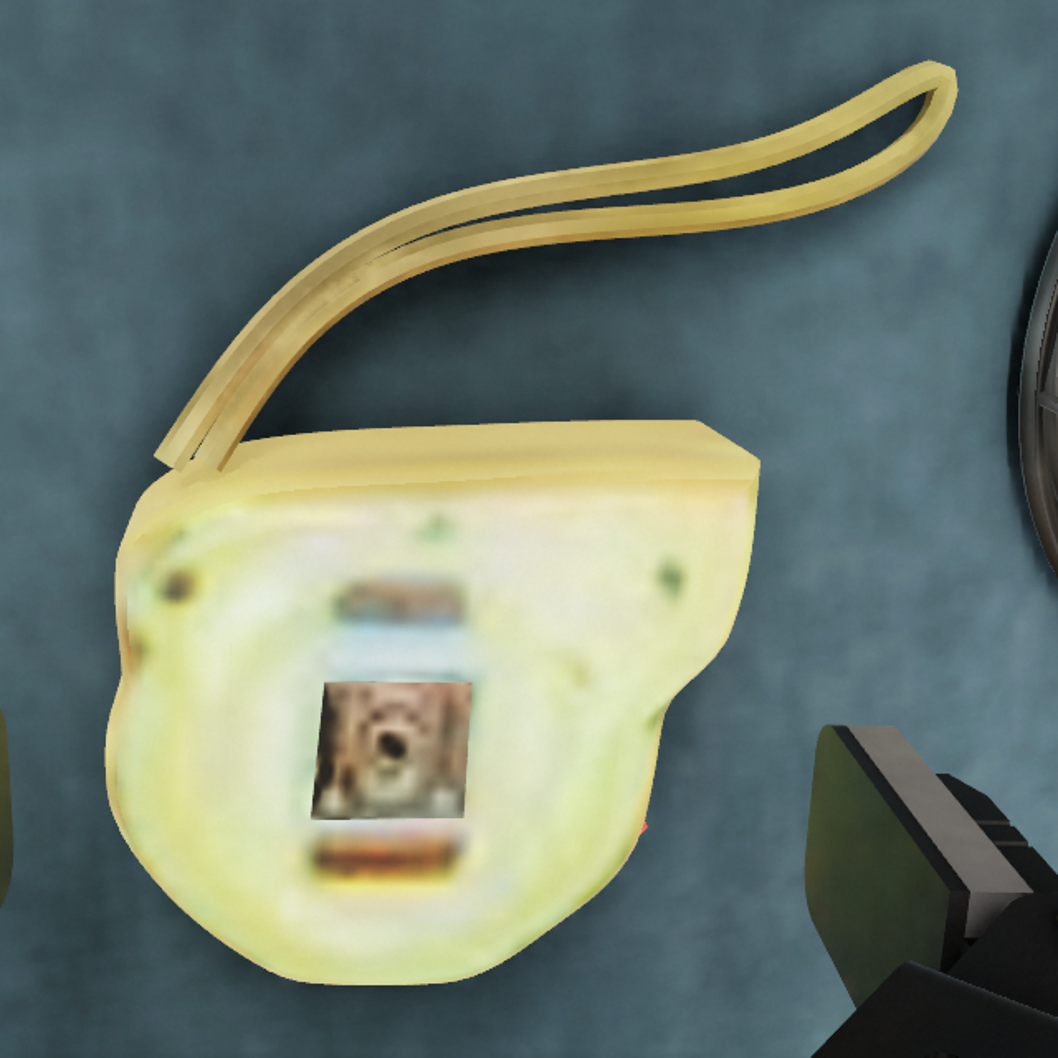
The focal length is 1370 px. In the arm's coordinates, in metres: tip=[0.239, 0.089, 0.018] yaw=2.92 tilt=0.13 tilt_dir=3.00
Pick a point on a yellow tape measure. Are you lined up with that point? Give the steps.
Yellow tape measure: at (351, 673)
Going straight down, the gripper lands at: (400, 739)
Offset right in the image ~ -0.006 m
Offset up in the image ~ 0.008 m
Image right, in the arm's axes = (cos(yaw), sin(yaw)) = (cos(2.92), sin(2.92)) = (-0.976, 0.220)
Image up, in the arm's axes = (-sin(yaw), cos(yaw)) = (-0.220, -0.976)
Move = offset right * image right + offset up * image up = -0.006 * (-0.976, 0.220) + 0.008 * (-0.220, -0.976) = (0.004, -0.009) m
New position = tip + move = (0.239, 0.089) + (0.004, -0.009) = (0.243, 0.080) m
Length of the move = sqrt(0.004**2 + (-0.009)**2) = 0.010 m
Lined up (within 0.02 m)? 0.010 < 0.02, so yes
